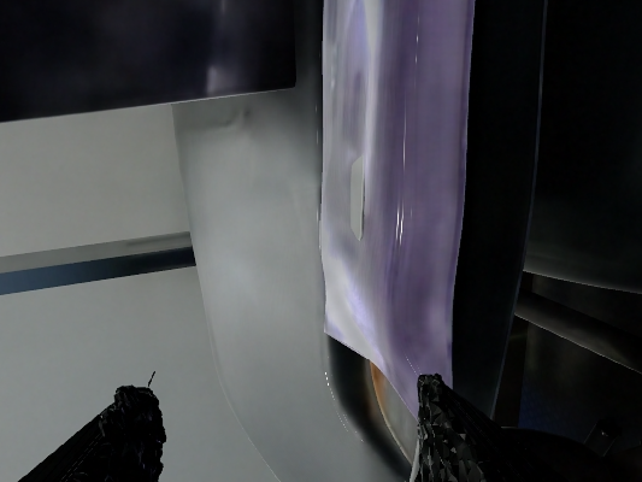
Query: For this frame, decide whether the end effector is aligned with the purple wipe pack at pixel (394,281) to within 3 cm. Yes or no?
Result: no
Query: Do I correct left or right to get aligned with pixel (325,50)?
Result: right
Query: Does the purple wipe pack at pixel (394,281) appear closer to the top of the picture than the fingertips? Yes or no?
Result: yes
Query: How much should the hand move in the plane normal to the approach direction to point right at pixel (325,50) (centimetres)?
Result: 2 cm right and 3 cm up
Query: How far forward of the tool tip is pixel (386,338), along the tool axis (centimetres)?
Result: 8 cm
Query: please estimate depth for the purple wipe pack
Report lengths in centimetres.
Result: 18 cm
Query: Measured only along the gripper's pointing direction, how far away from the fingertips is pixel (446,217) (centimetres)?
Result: 8 cm
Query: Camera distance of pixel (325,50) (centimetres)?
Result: 23 cm
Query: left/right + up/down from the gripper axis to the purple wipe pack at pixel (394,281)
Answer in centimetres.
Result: 3 cm right and 2 cm down
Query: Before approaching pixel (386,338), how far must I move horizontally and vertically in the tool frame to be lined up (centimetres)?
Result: 3 cm right and 5 cm down
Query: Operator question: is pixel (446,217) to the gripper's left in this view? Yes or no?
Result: no
